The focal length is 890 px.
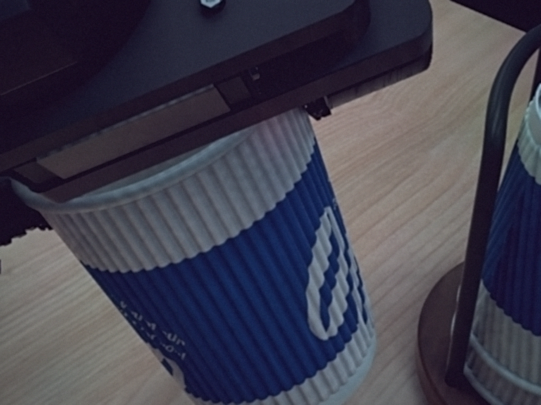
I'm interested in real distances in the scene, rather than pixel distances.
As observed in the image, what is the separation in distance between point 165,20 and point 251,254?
85 millimetres

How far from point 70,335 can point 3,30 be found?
0.271 metres

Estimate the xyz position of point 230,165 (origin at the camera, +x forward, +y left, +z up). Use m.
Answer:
(0.189, 0.009, 0.008)

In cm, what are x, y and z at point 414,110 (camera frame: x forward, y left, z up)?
(45.9, -7.5, 4.8)

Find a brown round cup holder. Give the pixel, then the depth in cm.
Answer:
[434,367], 32.3 cm

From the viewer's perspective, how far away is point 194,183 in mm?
188

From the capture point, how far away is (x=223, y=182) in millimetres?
190

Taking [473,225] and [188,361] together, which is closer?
[188,361]

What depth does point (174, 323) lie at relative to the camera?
212mm

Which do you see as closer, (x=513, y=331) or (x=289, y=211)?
(x=289, y=211)

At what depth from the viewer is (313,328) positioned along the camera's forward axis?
0.222m

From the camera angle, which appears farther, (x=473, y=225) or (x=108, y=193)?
(x=473, y=225)

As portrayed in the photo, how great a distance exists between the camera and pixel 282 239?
8.11 inches

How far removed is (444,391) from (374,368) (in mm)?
33

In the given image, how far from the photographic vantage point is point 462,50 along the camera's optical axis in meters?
0.500

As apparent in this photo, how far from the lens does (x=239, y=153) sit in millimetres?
190

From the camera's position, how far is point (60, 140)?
5.12 inches

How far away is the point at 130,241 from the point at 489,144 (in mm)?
108
